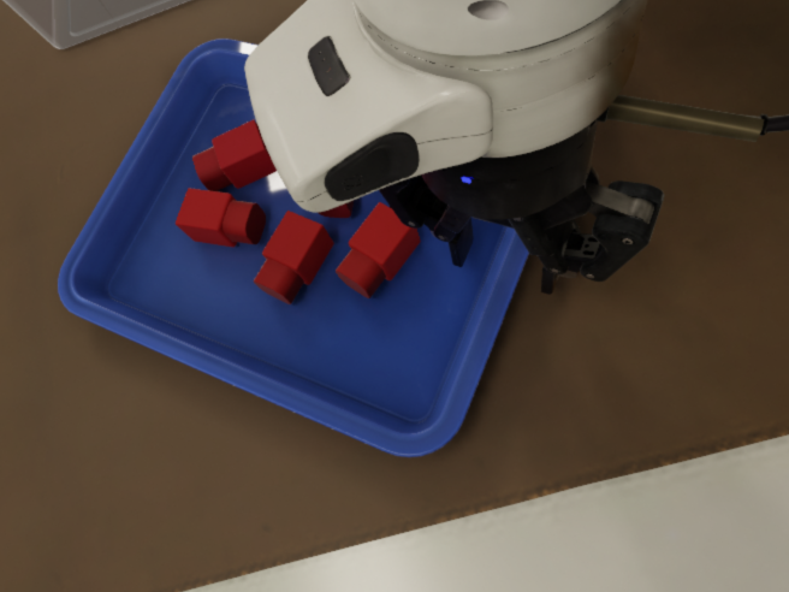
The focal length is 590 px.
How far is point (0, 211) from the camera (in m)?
0.544
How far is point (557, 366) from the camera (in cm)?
38.9
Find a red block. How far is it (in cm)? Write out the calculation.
Location: (200, 207)
Opposite edges: (179, 212), (264, 225)
Apparent size = √((264 - 179)² + (225 - 212)²) = 86 px
True size ≈ 6.5 cm
Depth = focal length · true size / apparent size = 590 · 6.5 / 86 = 44.6 cm
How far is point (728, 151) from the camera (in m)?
0.413
